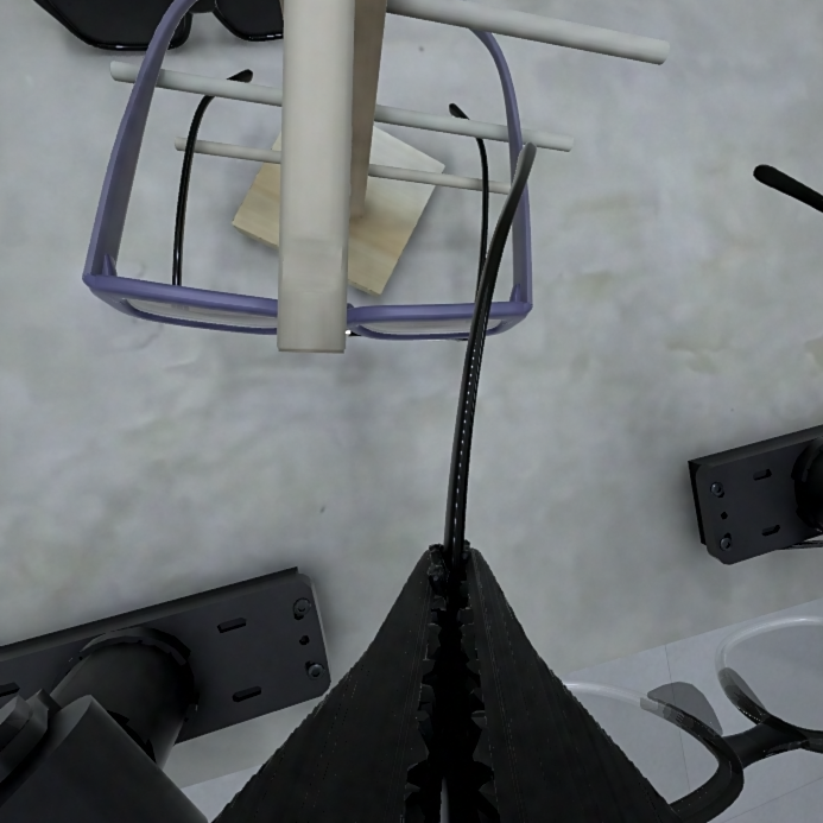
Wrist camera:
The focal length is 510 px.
### What's the horizontal offset of the purple sunglasses located at column 130, row 293 from the tool tip in this view? Measure in centimetres.
left 9.7 cm

### Along the approach direction, how far must the gripper still advance to reach the purple sunglasses located at column 130, row 293? Measure in centimetres.
7.4 cm

### Should the gripper go up or down in the onboard camera view so it's aimed squarely at the purple sunglasses located at column 130, row 293?
up

